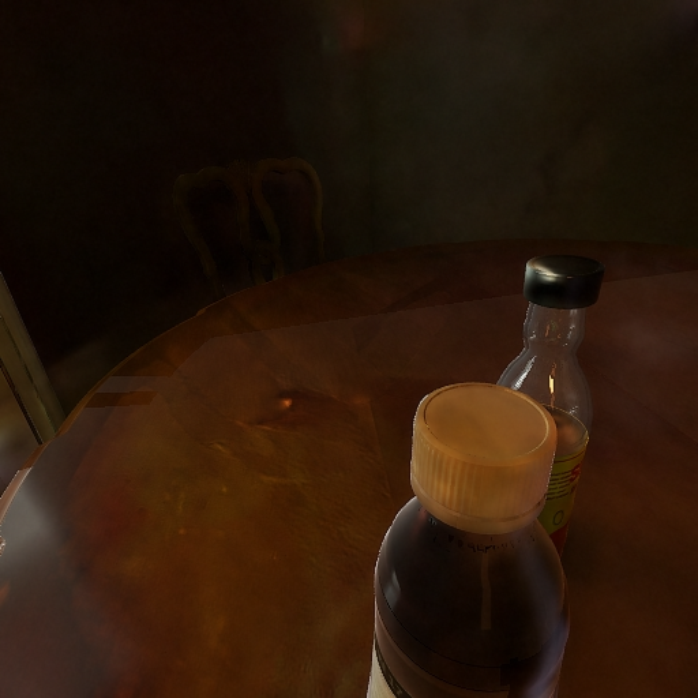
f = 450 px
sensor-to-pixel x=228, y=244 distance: 1.40 meters.
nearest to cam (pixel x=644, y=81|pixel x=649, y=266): Pixel x=649, y=266.
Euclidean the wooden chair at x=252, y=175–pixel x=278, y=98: 0.37 meters.
